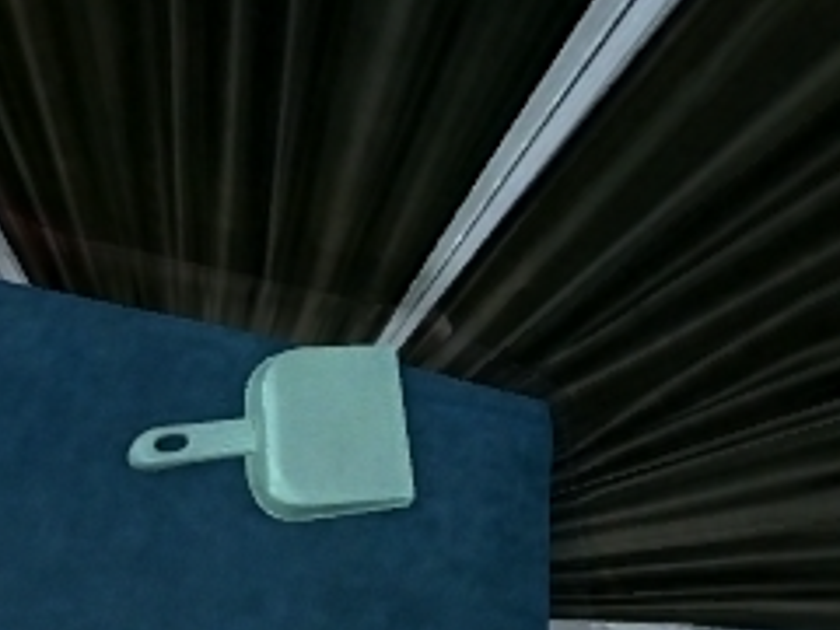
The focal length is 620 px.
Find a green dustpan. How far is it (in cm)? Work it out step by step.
Position in the image: (330, 463)
Endpoints: (258, 367), (277, 517)
Apparent size = sqrt((277 - 258)^2 + (517 - 367)^2) = 151 px
True size: about 11.7 cm
Depth = focal length * true size / apparent size = 620 * 11.7 / 151 = 48.0 cm
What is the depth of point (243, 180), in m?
0.592
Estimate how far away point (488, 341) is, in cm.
75.1
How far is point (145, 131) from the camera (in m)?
0.533
